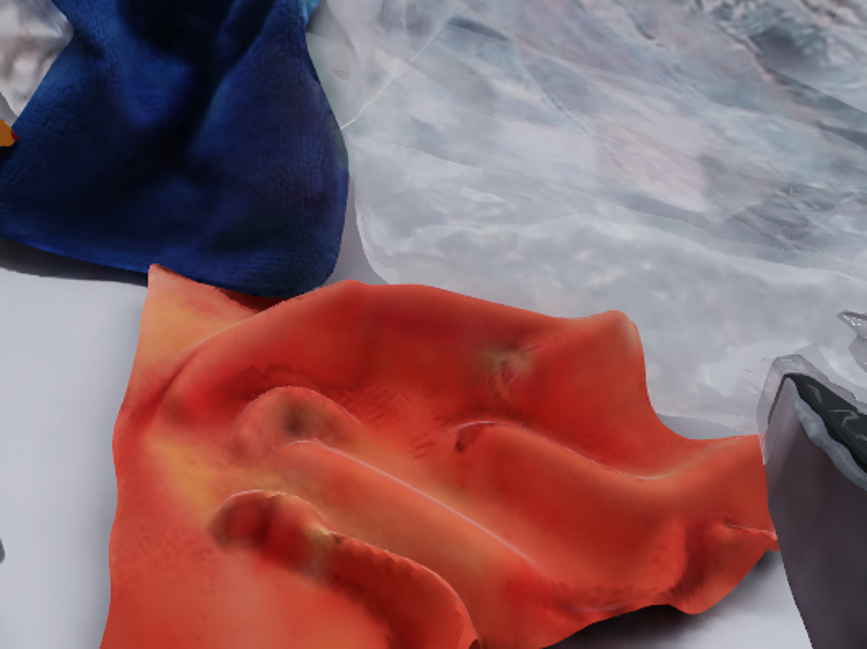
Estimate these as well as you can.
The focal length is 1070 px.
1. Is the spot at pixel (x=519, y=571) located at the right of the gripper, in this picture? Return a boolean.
true
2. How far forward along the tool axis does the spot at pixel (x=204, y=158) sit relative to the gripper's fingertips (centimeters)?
approx. 25.4 centimeters
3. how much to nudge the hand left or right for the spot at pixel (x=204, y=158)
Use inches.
2.1 inches to the left
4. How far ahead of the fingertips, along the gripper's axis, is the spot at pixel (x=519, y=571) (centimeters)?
approx. 9.0 centimeters
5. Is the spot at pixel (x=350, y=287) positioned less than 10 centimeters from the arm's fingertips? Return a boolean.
false
